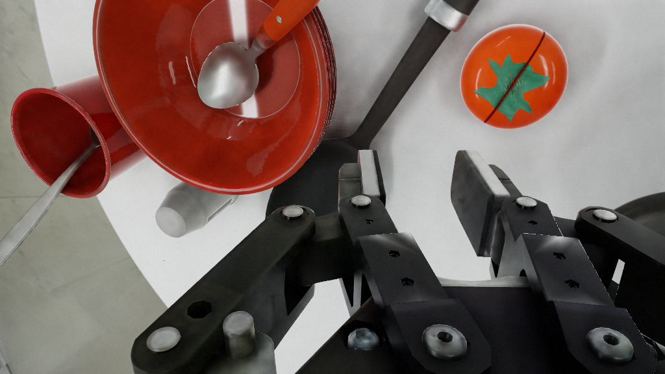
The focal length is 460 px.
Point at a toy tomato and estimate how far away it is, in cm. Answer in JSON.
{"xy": [532, 99], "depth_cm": 25.6}
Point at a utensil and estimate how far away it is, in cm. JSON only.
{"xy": [12, 243], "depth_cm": 33.8}
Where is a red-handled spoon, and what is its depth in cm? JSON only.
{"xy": [221, 75], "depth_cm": 33.4}
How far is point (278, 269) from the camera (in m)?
0.103
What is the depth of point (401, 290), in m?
0.085
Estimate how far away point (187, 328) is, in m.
0.083
